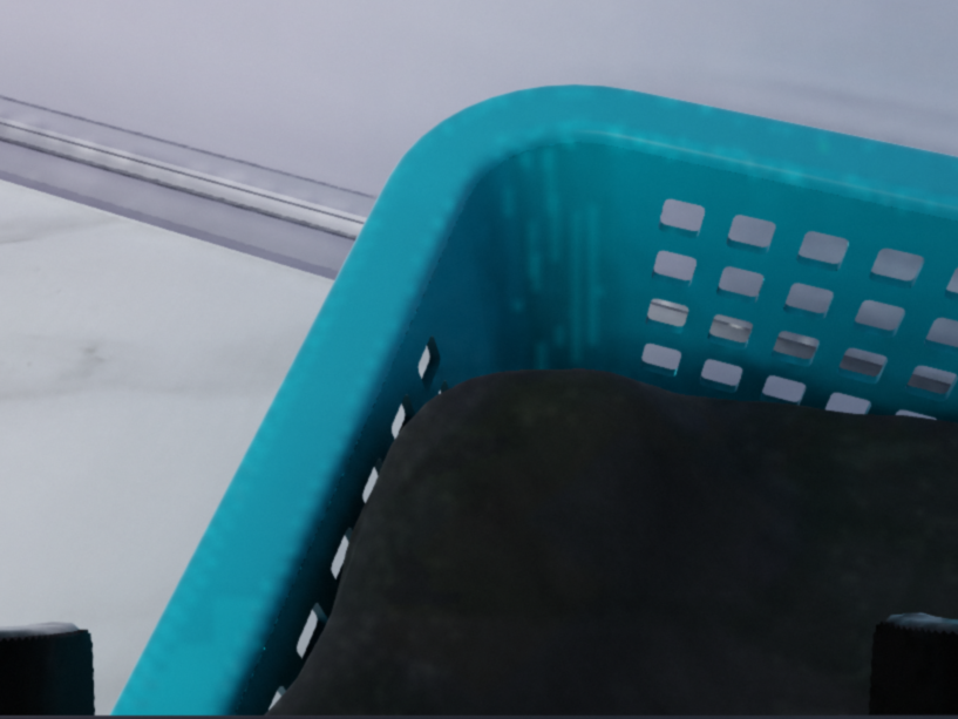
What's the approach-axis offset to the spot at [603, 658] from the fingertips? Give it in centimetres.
3.4 cm
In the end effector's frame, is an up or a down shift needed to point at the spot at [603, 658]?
down
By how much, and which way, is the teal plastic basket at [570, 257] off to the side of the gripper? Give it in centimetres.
2.9 cm right
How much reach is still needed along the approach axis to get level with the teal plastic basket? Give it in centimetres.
12.1 cm
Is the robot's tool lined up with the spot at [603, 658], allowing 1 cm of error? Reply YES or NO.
NO
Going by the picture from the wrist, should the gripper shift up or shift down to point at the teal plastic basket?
up
